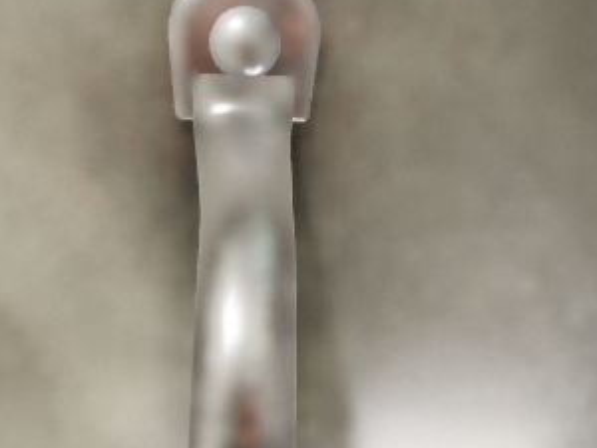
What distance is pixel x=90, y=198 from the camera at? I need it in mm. Approximately 172 millimeters.
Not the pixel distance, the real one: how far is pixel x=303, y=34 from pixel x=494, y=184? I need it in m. It comes to 0.034 meters.
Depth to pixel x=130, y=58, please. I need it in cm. I'd say 16.7 centimeters.
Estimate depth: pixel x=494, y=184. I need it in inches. Around 7.0 inches.
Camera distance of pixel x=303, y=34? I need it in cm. I'd estimate 16.5 centimeters.
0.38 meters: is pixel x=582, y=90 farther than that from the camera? No.
